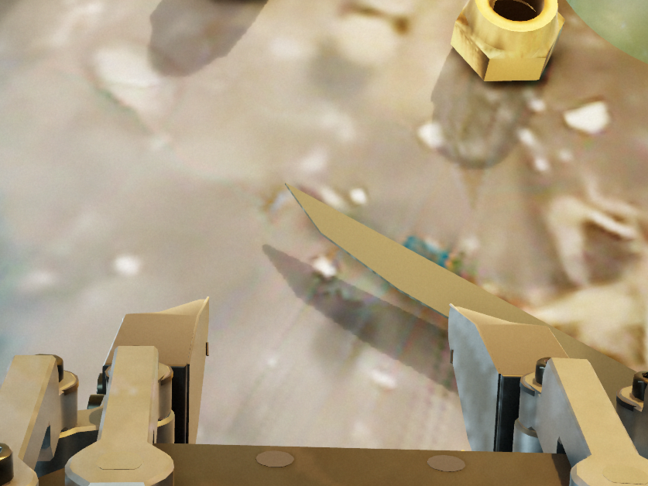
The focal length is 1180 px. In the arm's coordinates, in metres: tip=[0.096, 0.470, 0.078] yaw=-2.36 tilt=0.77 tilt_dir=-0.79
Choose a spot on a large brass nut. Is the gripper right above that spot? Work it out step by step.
Large brass nut: pixel (513, 45)
Spot straight below the gripper: (318, 378)
Offset right in the picture ≈ 0.048 m
Offset up in the picture ≈ 0.085 m
Picture right, in the arm's axes = (cos(yaw), sin(yaw)) = (cos(-2.36), sin(-2.36)) = (-0.710, -0.704)
Picture up, in the arm's axes = (-sin(yaw), cos(yaw)) = (0.704, -0.710)
Move = offset right × picture right + offset up × picture up = 0.048 × (-0.710, -0.704) + 0.085 × (0.704, -0.710) = (0.026, -0.094) m
Target = tip + move = (0.096, 0.470) + (0.026, -0.094) = (0.122, 0.376) m
Distance to move = √(0.026² + (-0.094)²) = 0.098 m
Lined up (within 0.02 m)? 0.098 ≥ 0.02, so no
